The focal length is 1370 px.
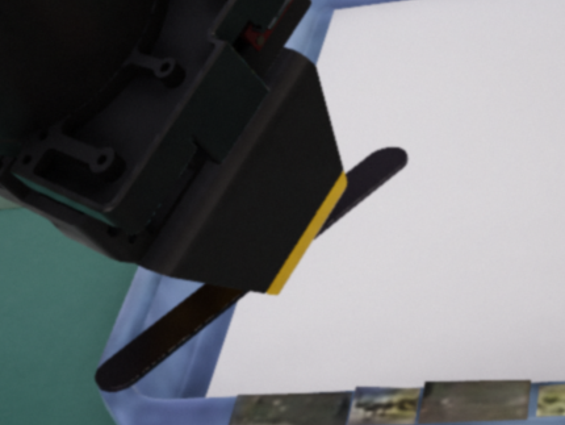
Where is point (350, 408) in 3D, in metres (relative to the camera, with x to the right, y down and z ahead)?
(0.019, 0.055, 0.387)

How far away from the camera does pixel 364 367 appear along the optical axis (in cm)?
44.2

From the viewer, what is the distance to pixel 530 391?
37.2 centimetres

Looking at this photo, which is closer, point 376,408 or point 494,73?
point 376,408

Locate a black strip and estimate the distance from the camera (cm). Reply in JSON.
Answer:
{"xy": [192, 319], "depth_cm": 35.4}

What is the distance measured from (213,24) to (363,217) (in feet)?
0.79

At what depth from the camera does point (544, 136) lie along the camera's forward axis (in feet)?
1.70

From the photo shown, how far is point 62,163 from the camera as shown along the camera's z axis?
28.1 cm

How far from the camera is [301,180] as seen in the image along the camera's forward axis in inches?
12.69

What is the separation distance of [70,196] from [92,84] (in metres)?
0.03

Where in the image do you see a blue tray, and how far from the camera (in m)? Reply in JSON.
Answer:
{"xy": [551, 416], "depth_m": 0.364}

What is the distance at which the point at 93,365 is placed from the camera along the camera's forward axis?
48.9 cm

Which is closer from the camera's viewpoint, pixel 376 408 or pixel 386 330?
pixel 376 408

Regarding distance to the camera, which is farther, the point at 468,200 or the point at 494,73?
the point at 494,73

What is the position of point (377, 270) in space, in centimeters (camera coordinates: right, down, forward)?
(3.3, 2.0, 48.0)

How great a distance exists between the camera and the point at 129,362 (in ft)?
1.13

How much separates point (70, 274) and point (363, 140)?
128 mm

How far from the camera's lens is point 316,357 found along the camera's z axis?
45.2 centimetres

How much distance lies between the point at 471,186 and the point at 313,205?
0.19m
